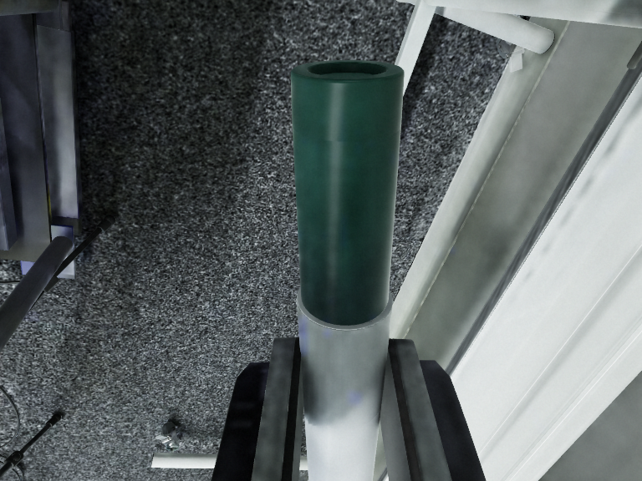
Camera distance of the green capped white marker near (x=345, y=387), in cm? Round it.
8 cm
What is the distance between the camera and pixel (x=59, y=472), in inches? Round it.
50 in
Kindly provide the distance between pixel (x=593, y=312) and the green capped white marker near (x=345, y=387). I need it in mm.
216 mm
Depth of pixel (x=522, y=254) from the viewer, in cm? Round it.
19 cm
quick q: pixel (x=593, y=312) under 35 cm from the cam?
yes
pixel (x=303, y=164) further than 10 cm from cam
no
